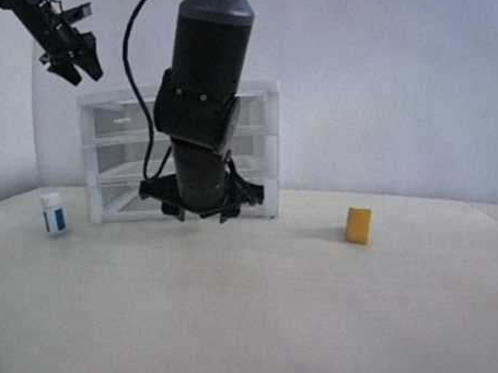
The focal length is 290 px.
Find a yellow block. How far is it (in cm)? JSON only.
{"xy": [359, 228], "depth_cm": 39.1}
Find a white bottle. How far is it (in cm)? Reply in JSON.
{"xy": [55, 216], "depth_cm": 42.8}
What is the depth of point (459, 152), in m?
0.594
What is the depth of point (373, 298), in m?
0.264
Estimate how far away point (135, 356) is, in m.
0.197
